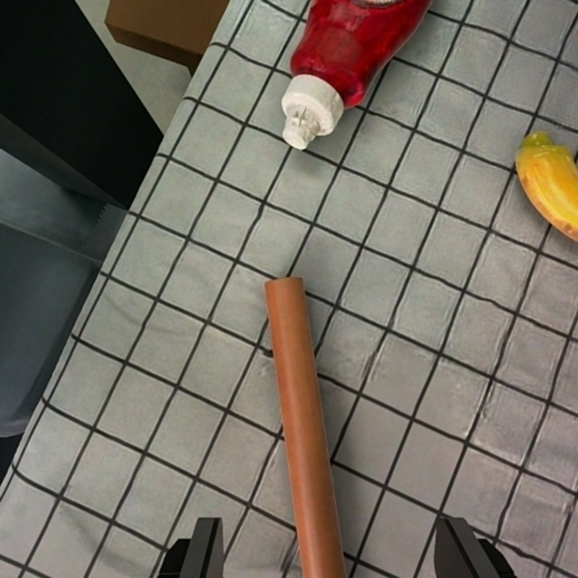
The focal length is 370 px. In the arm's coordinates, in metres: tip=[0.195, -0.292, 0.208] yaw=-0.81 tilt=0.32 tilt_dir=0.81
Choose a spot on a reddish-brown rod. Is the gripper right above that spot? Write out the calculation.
Reddish-brown rod: pixel (312, 504)
Where the gripper would land: (313, 441)
Gap right in the image ≈ -0.001 m
Gap up in the image ≈ -0.035 m
Image right, in the arm's axes = (cos(yaw), sin(yaw)) = (cos(-0.81), sin(-0.81)) = (0.689, -0.724)
Image up, in the arm's axes = (-sin(yaw), cos(yaw)) = (0.724, 0.689)
Move = gap right * image right + gap up * image up = -0.001 * (0.689, -0.724) + (-0.035) * (0.724, 0.689) = (-0.026, -0.023) m
Goal = tip + move = (0.195, -0.292) + (-0.026, -0.023) = (0.169, -0.315) m
Length of the move = sqrt((-0.026)^2 + (-0.023)^2) = 0.035 m
Lined up (within 0.02 m)? 0.035 >= 0.02, so no
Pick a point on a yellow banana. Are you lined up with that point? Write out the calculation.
Yellow banana: pixel (559, 200)
Where the gripper would land: (313, 441)
Gap right in the image ≈ 0.161 m
Gap up in the image ≈ 0.149 m
Image right, in the arm's axes = (cos(yaw), sin(yaw)) = (cos(-0.81), sin(-0.81)) = (0.689, -0.724)
Image up, in the arm's axes = (-sin(yaw), cos(yaw)) = (0.724, 0.689)
Move = gap right * image right + gap up * image up = 0.161 * (0.689, -0.724) + 0.149 * (0.724, 0.689) = (0.219, -0.014) m
Goal = tip + move = (0.195, -0.292) + (0.219, -0.014) = (0.414, -0.306) m
Length of the move = sqrt(0.219^2 + (-0.014)^2) = 0.219 m
Lined up (within 0.02 m)? 0.219 >= 0.02, so no
